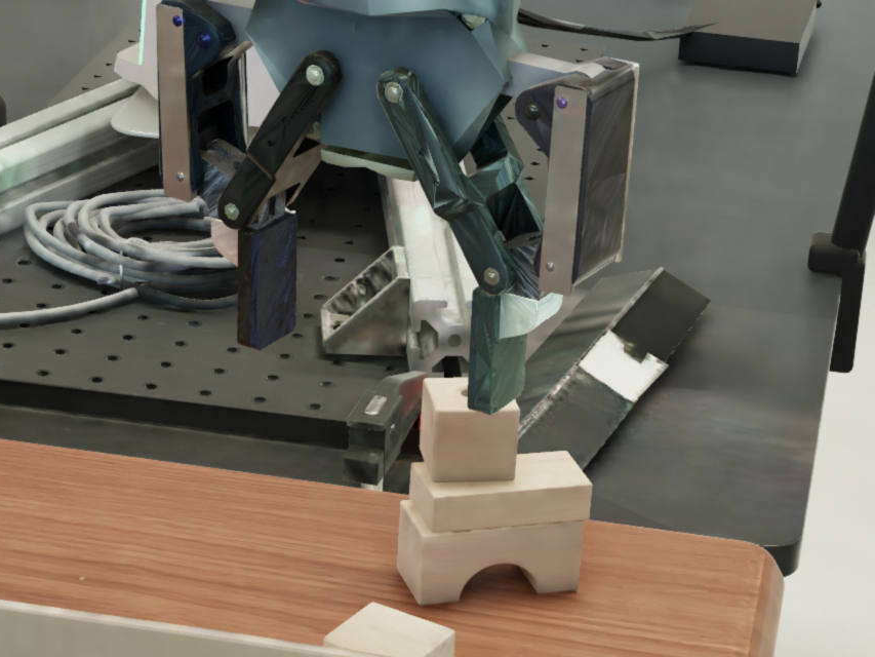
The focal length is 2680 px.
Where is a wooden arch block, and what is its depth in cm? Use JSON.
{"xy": [547, 555], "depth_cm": 97.3}
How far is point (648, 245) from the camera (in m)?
1.438
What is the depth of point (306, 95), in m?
0.746
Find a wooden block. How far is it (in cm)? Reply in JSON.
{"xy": [545, 478], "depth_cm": 96.9}
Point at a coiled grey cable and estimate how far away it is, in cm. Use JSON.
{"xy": [114, 219], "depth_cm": 137.5}
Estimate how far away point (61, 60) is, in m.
1.699
